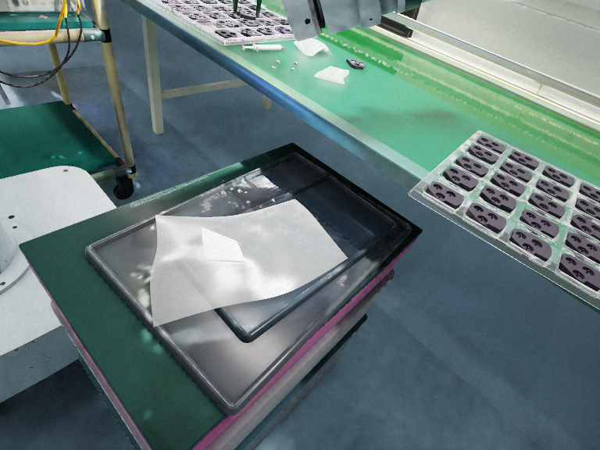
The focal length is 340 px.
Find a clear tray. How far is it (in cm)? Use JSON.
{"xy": [204, 28], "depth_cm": 74.3}
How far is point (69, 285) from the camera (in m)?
0.445
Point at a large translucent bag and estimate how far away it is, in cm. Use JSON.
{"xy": [294, 246], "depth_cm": 54.2}
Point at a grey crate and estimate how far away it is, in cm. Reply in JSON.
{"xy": [357, 312], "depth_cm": 67.1}
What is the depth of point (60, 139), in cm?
131.9
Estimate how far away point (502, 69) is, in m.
0.953
